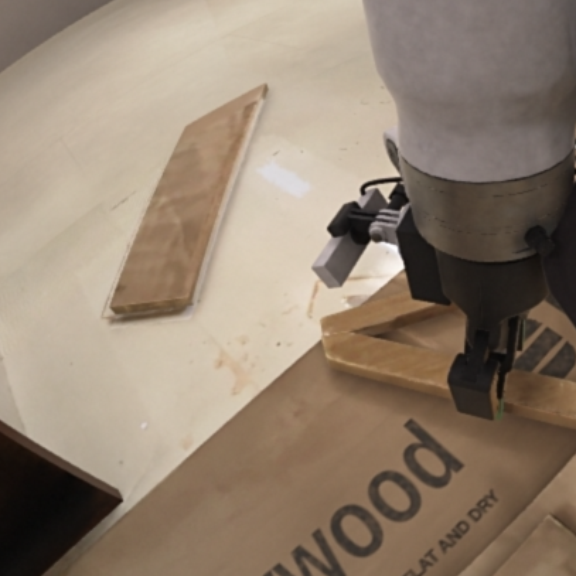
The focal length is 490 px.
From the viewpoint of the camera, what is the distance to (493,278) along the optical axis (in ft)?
0.774

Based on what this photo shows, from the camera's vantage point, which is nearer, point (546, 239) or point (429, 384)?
point (546, 239)

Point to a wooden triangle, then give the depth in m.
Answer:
(341, 348), 0.450 m

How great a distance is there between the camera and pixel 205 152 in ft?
2.862

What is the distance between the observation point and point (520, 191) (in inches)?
7.37

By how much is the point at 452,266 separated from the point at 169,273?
49.9 centimetres

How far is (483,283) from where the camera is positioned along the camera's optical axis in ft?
0.794

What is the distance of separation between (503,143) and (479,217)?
38 millimetres

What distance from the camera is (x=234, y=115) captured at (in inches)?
37.00

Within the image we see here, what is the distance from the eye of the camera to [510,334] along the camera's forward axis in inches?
11.20

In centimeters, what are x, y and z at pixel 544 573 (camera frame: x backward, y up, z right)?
(-25.3, -19.1, 16.7)

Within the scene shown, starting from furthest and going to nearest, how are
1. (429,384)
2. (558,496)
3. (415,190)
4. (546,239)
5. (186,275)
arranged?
1. (186,275)
2. (429,384)
3. (558,496)
4. (415,190)
5. (546,239)

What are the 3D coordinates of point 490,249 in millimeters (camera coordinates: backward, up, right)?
(-213, 19, 94)

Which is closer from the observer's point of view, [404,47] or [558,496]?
[404,47]

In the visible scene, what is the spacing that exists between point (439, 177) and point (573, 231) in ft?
0.239

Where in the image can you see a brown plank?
(198, 160)

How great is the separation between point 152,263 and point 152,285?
1.77 inches

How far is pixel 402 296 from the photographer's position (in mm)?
473

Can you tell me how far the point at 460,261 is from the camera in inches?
9.47
